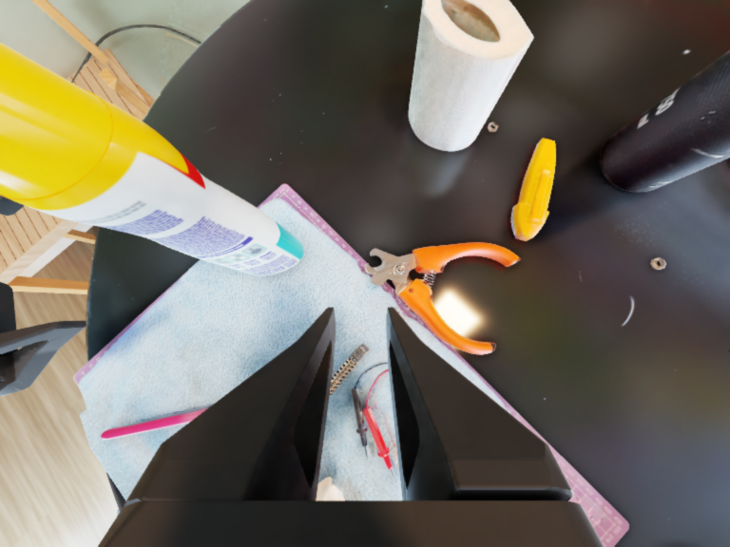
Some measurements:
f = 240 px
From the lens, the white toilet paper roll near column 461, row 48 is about 16.9 centimetres away.
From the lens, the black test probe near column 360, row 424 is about 21.8 centimetres away.
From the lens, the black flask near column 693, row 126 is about 18.1 centimetres away.
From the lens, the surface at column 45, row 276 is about 110.2 centimetres away.
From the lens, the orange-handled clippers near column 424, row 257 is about 23.9 centimetres away.
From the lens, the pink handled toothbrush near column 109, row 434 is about 22.9 centimetres away.
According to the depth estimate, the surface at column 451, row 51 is 17.3 centimetres from the camera.
